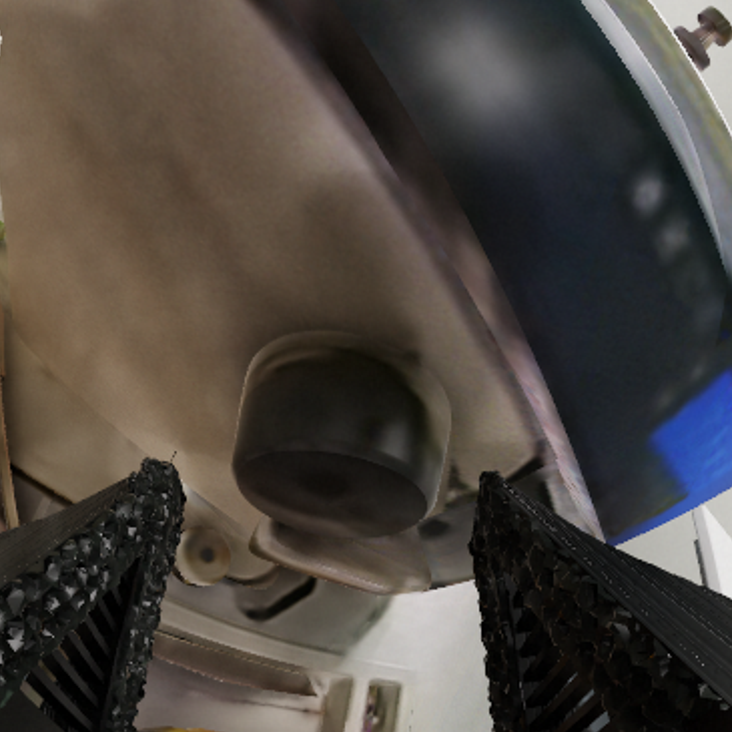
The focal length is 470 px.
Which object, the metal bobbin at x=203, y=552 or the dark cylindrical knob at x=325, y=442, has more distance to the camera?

metal bobbin

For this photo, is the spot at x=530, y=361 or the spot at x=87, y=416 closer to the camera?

spot at x=530, y=361

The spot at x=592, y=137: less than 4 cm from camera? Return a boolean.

false

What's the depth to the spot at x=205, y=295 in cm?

10.5

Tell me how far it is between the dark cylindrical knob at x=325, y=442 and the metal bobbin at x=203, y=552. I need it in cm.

10.7

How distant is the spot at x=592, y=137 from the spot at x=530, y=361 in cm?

4.5

